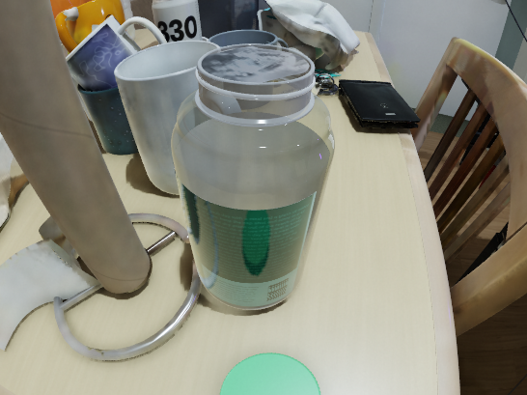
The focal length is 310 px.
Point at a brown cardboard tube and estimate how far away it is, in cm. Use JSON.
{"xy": [9, 79], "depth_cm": 8.5}
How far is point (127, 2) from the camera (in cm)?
57.8
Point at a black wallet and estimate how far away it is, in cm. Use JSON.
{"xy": [376, 111], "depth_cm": 35.1}
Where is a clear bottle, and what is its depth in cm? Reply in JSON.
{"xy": [260, 184], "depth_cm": 12.0}
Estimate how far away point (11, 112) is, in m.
0.095
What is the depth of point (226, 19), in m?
0.416
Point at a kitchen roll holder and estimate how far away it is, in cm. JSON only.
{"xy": [166, 334], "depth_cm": 19.3}
